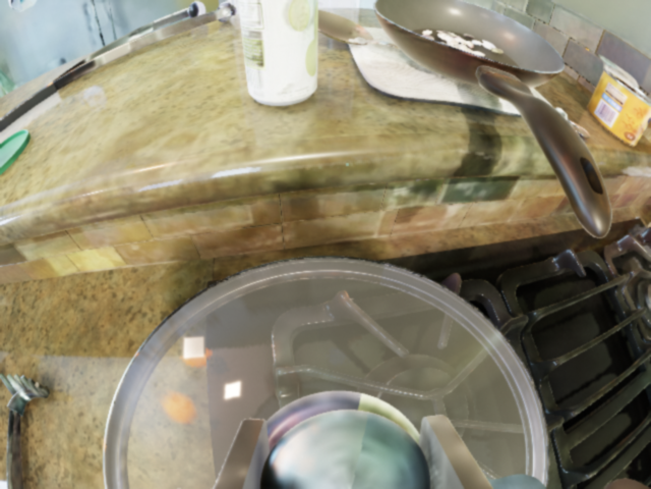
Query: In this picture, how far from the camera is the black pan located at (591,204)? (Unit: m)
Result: Looks like 0.091 m.
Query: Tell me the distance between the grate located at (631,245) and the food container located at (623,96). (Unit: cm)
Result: Best guess: 22.6 cm.
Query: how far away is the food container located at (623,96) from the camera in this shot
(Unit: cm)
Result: 19.9 cm.
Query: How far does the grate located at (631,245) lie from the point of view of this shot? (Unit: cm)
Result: Maybe 29.5 cm.
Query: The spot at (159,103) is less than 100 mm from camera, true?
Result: No.
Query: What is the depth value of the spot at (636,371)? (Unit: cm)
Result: It's about 23.1 cm away.
